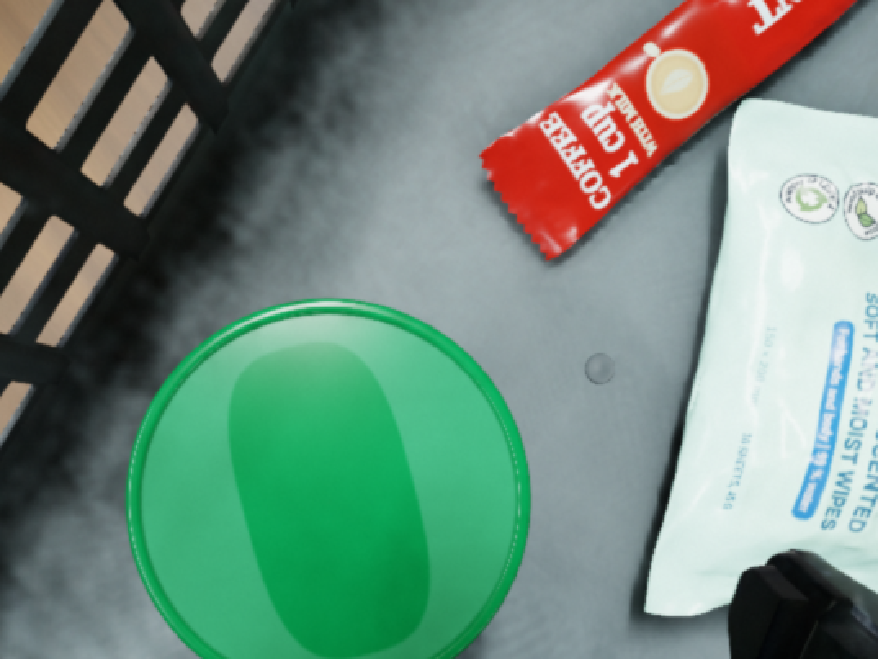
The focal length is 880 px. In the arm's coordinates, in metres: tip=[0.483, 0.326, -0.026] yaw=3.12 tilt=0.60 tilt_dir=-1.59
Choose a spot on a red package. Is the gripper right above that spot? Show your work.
Red package: at (769, 2)
Spot straight below the gripper: (352, 538)
Gap right in the picture ≈ 0.098 m
Gap up in the picture ≈ 0.123 m
Picture right, in the arm's axes = (cos(yaw), sin(yaw)) = (cos(3.12), sin(3.12)) = (-1.000, 0.022)
Picture up, in the arm's axes = (-sin(yaw), cos(yaw)) = (-0.022, -1.000)
Move = gap right · picture right + gap up · picture up = 0.098 · (-1.000, 0.022) + 0.123 · (-0.022, -1.000) = (-0.101, -0.121) m
Target = tip + move = (0.483, 0.326) + (-0.101, -0.121) = (0.382, 0.205) m
Distance to move = √((-0.101)² + (-0.121)²) = 0.158 m
Lined up (within 0.02 m)? 0.158 ≥ 0.02, so no
